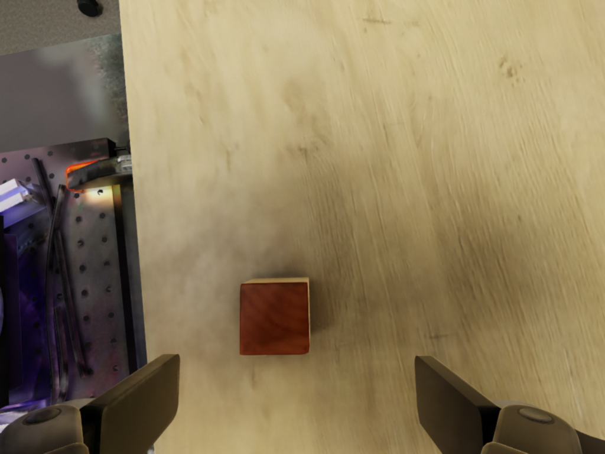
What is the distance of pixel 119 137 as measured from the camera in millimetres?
302

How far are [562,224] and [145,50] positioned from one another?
339 millimetres

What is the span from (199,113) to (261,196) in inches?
3.23

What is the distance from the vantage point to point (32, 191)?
0.27m

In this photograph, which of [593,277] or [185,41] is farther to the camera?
[185,41]

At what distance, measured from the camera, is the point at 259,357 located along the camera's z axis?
0.18 meters

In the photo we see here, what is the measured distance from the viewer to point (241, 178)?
0.657ft

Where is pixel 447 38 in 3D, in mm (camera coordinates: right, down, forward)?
(112, -146, 208)

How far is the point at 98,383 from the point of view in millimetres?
260

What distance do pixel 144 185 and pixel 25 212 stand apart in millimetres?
179

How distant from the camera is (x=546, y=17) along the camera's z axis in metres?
0.21

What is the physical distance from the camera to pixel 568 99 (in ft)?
0.65

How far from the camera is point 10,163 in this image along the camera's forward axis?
0.29 metres

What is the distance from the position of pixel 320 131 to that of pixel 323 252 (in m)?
0.09

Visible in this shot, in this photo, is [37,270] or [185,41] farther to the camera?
[37,270]

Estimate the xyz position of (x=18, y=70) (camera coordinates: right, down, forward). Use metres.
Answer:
(-0.334, -0.184, 0.316)

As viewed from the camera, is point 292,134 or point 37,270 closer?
point 292,134

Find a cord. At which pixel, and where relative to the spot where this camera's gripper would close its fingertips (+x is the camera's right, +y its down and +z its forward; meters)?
(72, 317), offset (-0.223, 0.030, 0.152)
